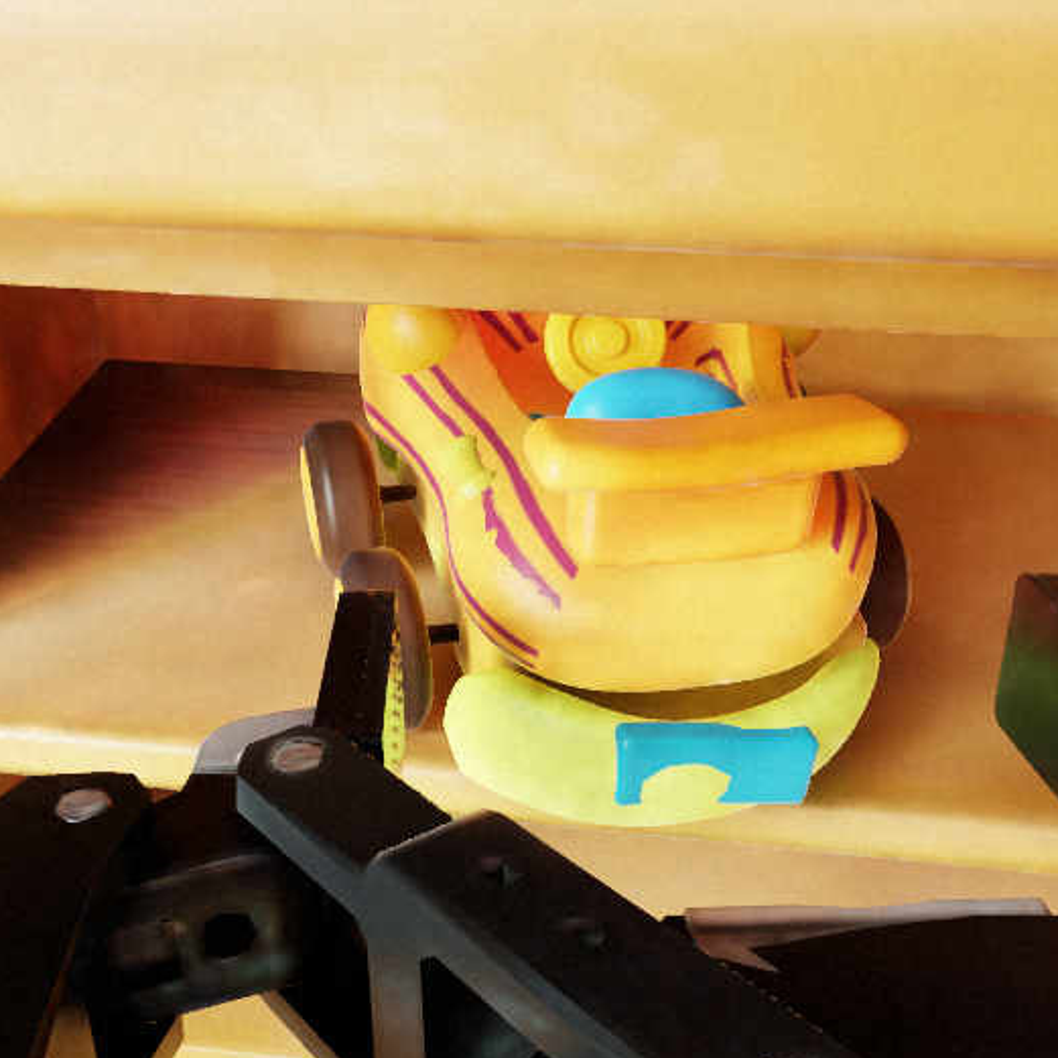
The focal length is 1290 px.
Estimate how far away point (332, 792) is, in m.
0.11
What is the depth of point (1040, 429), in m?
0.29
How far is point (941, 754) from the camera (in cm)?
20.2
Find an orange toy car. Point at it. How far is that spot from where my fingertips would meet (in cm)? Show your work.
Where the fingertips would meet: at (689, 618), depth: about 17.3 cm
Orange toy car: at (705, 539), depth: about 16.6 cm
Forward = object depth - fingertip depth = 16.6 - 17.3 = -0.7 cm
Right of the fingertips: about 0.1 cm
Down from the fingertips: about -1.0 cm
Straight-line distance = sqrt(forward^2 + right^2 + down^2) = sqrt((-0.7)^2 + 0.1^2 + (-1.0)^2) = 1.2 cm
